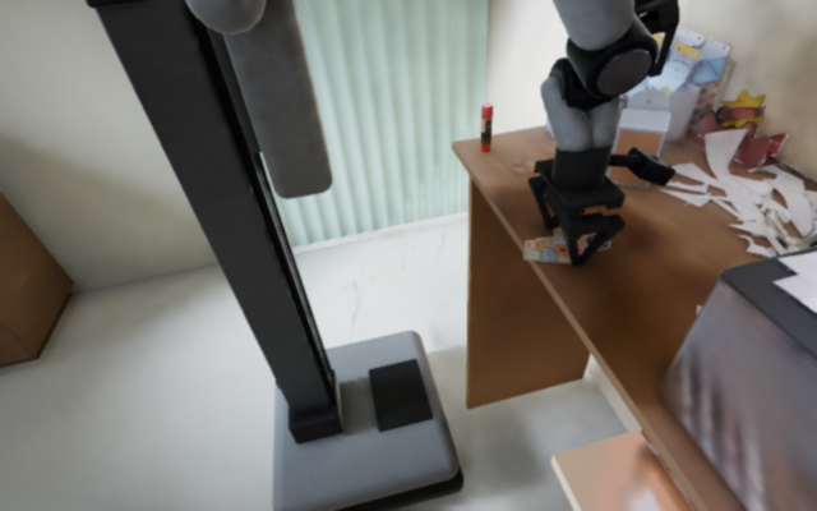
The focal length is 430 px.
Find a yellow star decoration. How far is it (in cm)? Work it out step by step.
Position in the image: (749, 111)
Endpoints: (722, 101), (760, 163)
Span in pixels = √((760 - 722)² + (163 - 101)²) = 73 px
Actual span ≈ 11.9 cm
Distance = focal length · actual span / span in pixels = 430 · 11.9 / 73 = 70.1 cm
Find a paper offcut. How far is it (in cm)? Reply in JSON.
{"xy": [724, 148], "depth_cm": 68.2}
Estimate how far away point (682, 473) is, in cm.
34.5
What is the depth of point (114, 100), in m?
1.526
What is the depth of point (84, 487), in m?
1.283
